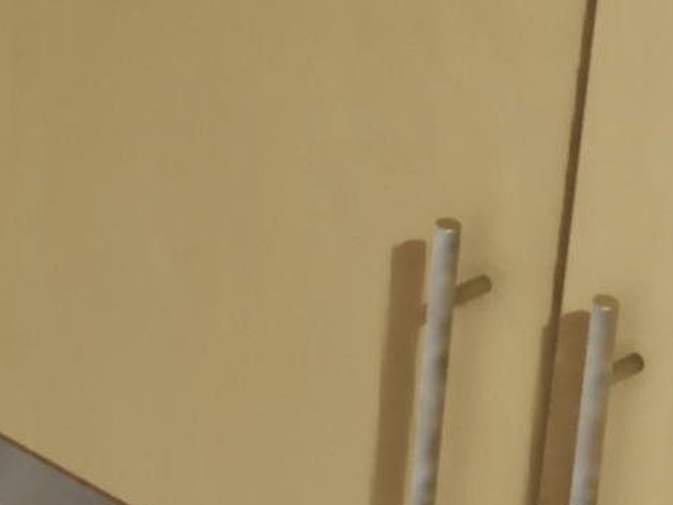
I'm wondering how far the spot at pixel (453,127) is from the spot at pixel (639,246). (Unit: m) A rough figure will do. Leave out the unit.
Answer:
0.1
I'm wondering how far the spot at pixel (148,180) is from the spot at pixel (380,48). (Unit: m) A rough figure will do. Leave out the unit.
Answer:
0.2
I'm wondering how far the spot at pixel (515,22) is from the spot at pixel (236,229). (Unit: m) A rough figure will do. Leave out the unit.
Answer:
0.2
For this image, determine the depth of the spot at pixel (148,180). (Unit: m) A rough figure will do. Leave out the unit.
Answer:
1.6
